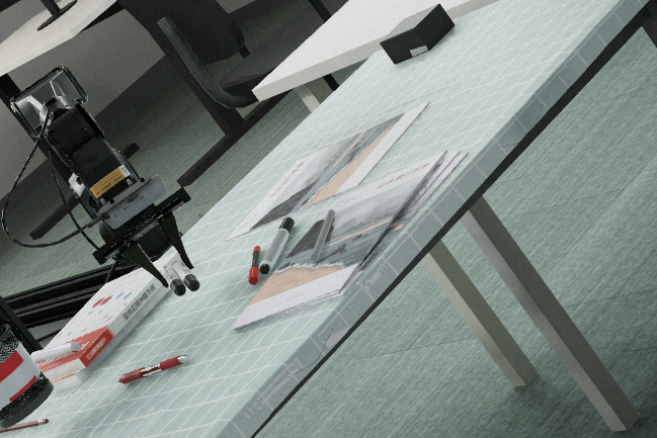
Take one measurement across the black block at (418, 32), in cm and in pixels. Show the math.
True size ≈ 11.2 cm
Edge pixels: (387, 54), (447, 13)
Apparent size = √((447 - 387)² + (54 - 13)²) = 73 px
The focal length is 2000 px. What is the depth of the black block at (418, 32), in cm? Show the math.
Distance from the camera = focal length · true size / apparent size = 2000 · 11.2 / 73 = 306.8 cm
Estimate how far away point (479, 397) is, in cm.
387.2
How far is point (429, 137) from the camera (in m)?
2.575
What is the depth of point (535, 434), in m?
3.557
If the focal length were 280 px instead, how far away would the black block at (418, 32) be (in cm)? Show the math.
Distance from the camera = focal length · true size / apparent size = 280 · 11.2 / 73 = 43.0 cm
